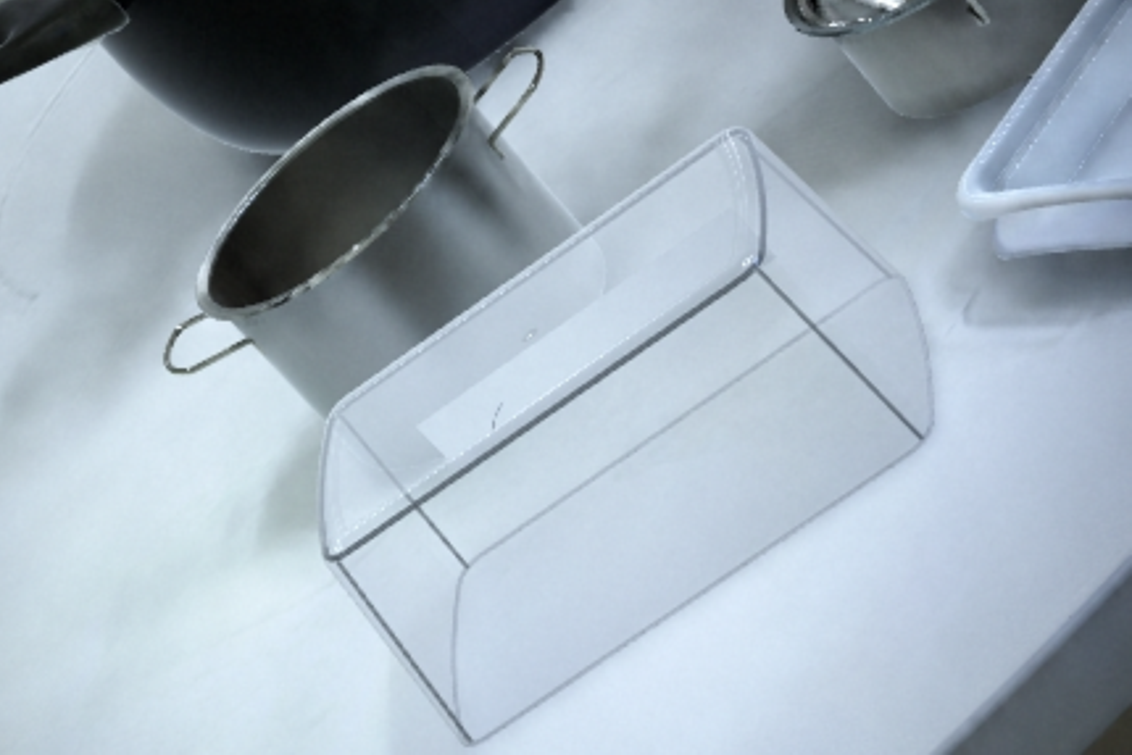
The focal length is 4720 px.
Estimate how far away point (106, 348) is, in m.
1.523
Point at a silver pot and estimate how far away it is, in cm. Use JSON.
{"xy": [354, 256], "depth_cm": 124.8}
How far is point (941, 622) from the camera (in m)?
1.046
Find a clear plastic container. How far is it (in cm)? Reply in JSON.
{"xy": [698, 327], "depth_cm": 110.0}
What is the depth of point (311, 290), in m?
1.258
